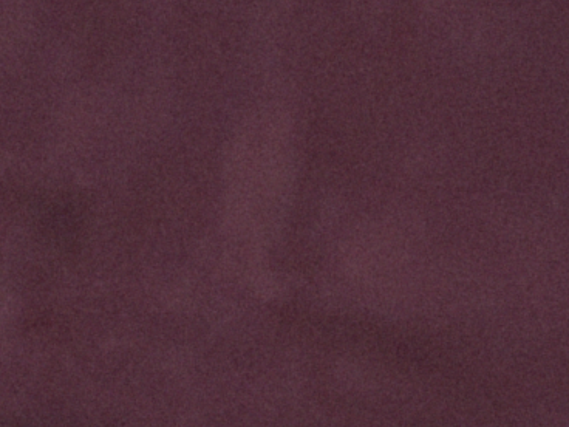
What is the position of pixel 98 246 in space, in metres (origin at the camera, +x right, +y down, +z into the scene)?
(-0.026, 0.005, 0.231)

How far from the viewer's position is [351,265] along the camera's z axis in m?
0.239

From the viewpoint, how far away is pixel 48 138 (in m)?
0.238

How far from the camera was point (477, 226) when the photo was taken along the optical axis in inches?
9.74

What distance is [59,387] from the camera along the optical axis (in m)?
0.220

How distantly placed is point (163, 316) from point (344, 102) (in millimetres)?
47

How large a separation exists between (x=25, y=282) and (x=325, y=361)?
43mm

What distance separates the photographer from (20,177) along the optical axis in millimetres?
234

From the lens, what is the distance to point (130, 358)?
0.224m

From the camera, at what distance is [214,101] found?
247mm

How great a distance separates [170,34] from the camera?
0.251 metres

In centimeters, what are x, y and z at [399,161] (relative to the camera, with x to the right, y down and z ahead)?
(1.7, -0.8, 25.0)

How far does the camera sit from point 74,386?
0.220 metres

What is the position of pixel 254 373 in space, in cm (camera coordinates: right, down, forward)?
(-0.4, 2.2, 22.7)
